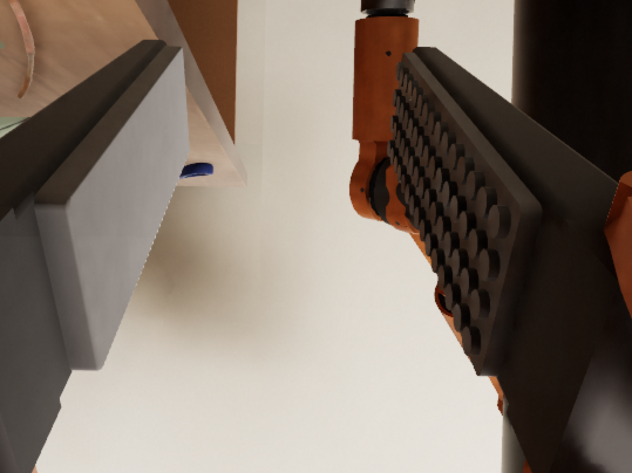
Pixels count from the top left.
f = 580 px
Query: i need the depth for the thin reddish-brown stick at pixel x=12, y=1
(Unit: m) Round it.
Result: 0.21 metres.
Query: What distance separates the surface at x=516, y=252 from the camera? (Unit: m) Round it.
Result: 0.05 metres.
Query: How far away does the surface at x=388, y=226 sit from the point where this was shot? (Unit: m) Round it.
Result: 1.05 metres.
Query: What is the depth value of the surface at x=426, y=171? (Unit: m) Round it.
Result: 0.09 metres.
Query: More than 0.7 metres between the camera and the surface at x=405, y=275? Yes or no?
Result: Yes.
Query: Is the surface at x=262, y=35 or the surface at x=543, y=66 the nearer one?
Result: The surface at x=543, y=66.
